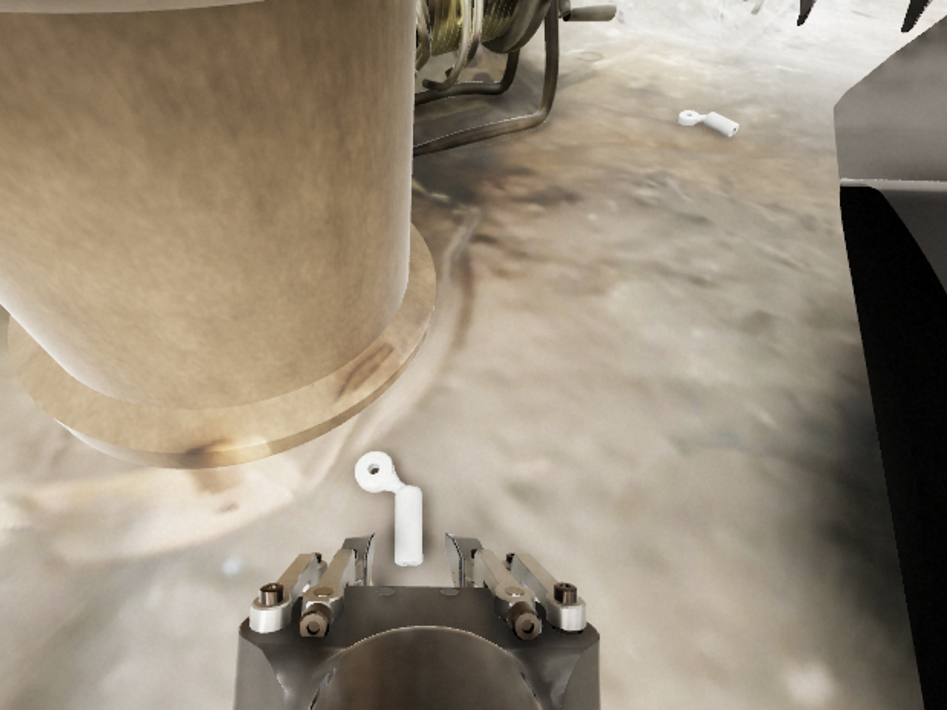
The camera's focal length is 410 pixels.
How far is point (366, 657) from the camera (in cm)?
7.7
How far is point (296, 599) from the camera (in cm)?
11.9
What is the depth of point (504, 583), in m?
0.12
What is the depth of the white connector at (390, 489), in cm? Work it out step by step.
Actual size ≈ 6.5 cm
Edge pixels: (373, 451), (422, 557)
Size in the image = √((422 − 373)² + (557 − 451)²) = 117 px
Depth = focal length × actual size / size in the image = 410 × 6.5 / 117 = 22.8 cm
